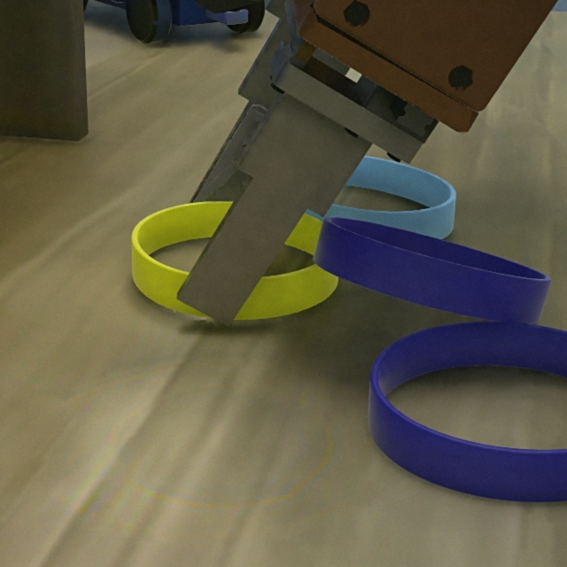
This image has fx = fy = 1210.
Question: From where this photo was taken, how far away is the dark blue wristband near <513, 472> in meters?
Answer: 0.247 metres

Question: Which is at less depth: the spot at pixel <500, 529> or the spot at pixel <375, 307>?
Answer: The spot at pixel <500, 529>

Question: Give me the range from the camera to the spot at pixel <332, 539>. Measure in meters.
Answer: 0.236 metres

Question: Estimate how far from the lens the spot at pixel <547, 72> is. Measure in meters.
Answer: 0.636 metres

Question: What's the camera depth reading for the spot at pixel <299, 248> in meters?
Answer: 0.381 metres

